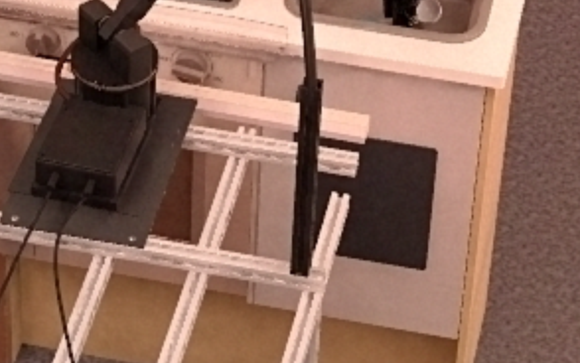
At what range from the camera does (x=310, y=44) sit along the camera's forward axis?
2.799 m

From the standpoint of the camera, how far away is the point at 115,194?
9.905 ft

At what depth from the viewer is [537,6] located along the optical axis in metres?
4.395

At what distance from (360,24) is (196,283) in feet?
1.511

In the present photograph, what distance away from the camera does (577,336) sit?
3841mm

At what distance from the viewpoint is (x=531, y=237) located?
3.988m

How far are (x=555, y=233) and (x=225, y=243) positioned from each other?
0.670 meters

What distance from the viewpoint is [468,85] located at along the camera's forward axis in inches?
128.77

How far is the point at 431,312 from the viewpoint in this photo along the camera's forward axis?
3520mm

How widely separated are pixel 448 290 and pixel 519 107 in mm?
773

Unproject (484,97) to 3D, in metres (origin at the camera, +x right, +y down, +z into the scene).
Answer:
(0.229, -0.099, 3.278)

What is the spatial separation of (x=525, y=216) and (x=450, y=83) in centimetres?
78.1

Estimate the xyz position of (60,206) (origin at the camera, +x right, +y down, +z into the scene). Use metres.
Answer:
(-0.250, 0.027, 3.034)

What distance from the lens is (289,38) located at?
3.281 meters

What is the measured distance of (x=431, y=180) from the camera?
337.4cm

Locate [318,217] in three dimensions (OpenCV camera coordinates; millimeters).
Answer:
(35, 45, 3452)
